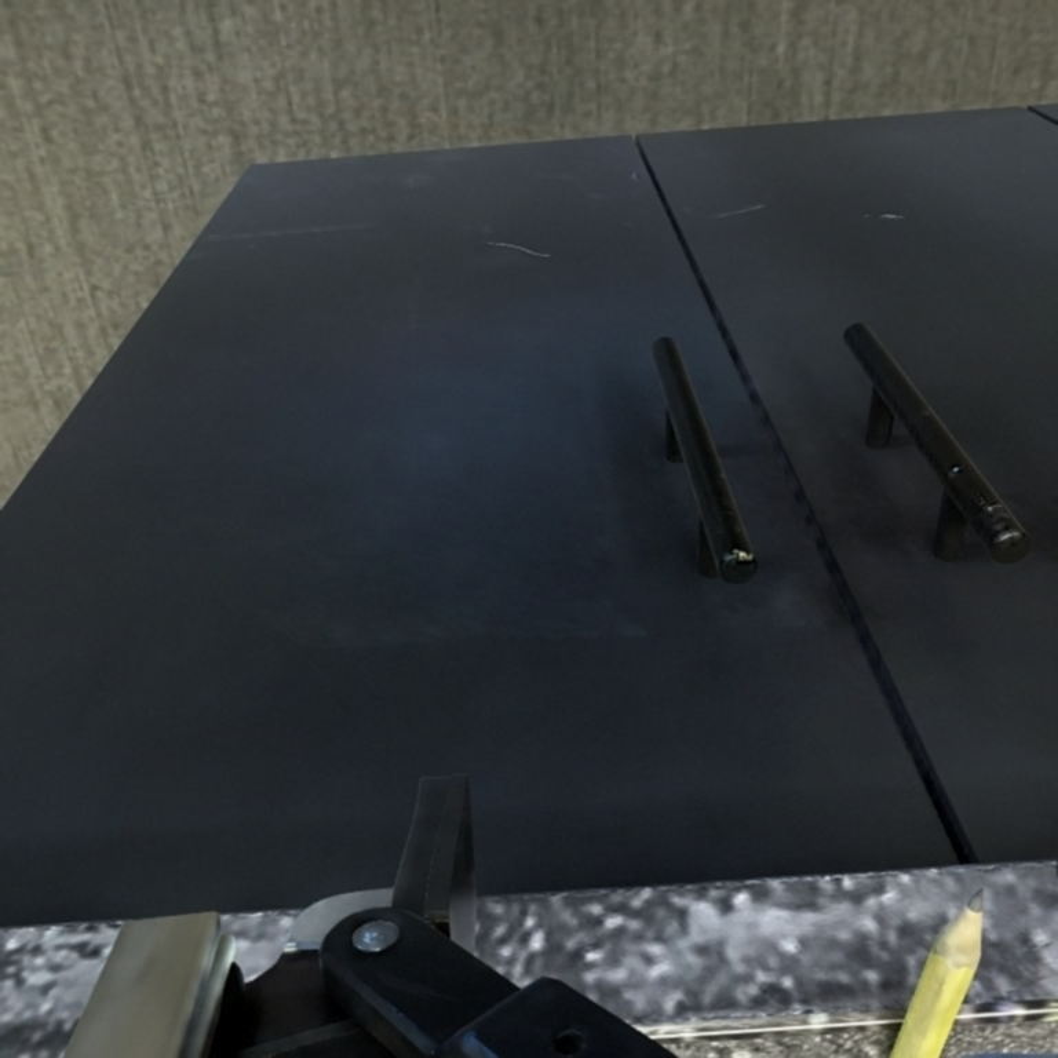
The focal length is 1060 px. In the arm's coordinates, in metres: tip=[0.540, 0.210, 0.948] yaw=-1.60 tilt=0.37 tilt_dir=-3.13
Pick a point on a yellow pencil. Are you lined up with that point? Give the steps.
Yellow pencil: at (947, 976)
Where the gripper would land: (540, 7)
Error right in the image ≈ 0.036 m
Error up in the image ≈ -0.045 m
Image right, in the arm's axes = (cos(yaw), sin(yaw)) = (cos(-1.60), sin(-1.60)) = (-0.029, -1.000)
Image up, in the arm's axes = (-sin(yaw), cos(yaw)) = (1.000, -0.029)
Move = error right × image right + error up × image up = 0.036 × (-0.029, -1.000) + (-0.045) × (1.000, -0.029) = (-0.046, -0.035) m
Target = tip + move = (0.540, 0.210) + (-0.046, -0.035) = (0.494, 0.175) m
Length of the move = √((-0.046)² + (-0.035)²) = 0.058 m
Lined up (within 0.02 m)? 0.058 ≥ 0.02, so no
